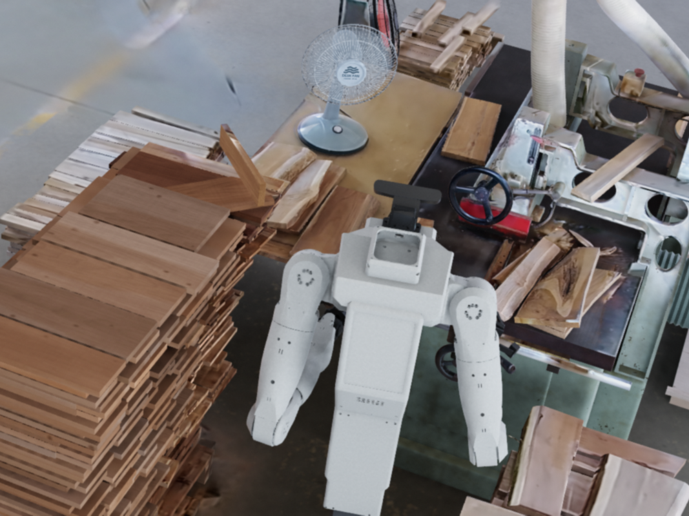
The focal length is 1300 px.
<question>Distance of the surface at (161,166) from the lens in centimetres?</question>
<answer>404 cm.</answer>
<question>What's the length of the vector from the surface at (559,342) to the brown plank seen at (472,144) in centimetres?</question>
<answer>113 cm.</answer>
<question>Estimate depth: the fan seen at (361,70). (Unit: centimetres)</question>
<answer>468 cm.</answer>
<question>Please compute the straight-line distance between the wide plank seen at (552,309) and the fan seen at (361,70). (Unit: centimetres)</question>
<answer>117 cm.</answer>
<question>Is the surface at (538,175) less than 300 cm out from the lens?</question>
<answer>No.</answer>
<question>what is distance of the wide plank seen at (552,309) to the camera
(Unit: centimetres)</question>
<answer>413 cm.</answer>
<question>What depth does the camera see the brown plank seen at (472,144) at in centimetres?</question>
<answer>501 cm.</answer>
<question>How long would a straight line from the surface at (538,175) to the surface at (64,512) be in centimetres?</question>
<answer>200 cm.</answer>
